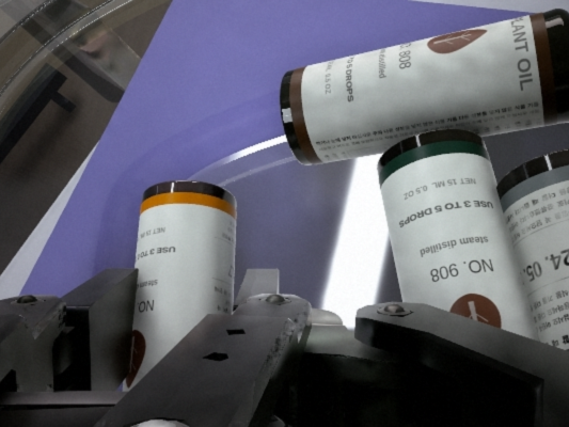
Prompt: Next, the distance between the spot at pixel (336,108) and the white bottle at (436,79). Answer in mm.
Response: 22 mm

Prompt: I'd like to know the distance between the spot at pixel (304,382) and the spot at pixel (453,250). Answer in mm.
Response: 40 mm

Prompt: Looking at this photo, what's the depth of the white bottle at (436,79), in mm?
Response: 130 mm

Prompt: Report the depth value at the spot at pixel (453,250). Answer in mm.
Response: 115 mm

Prompt: I'm wondering how far the spot at pixel (136,275) is from the spot at pixel (141,289). Answer in mm.
Response: 4 mm

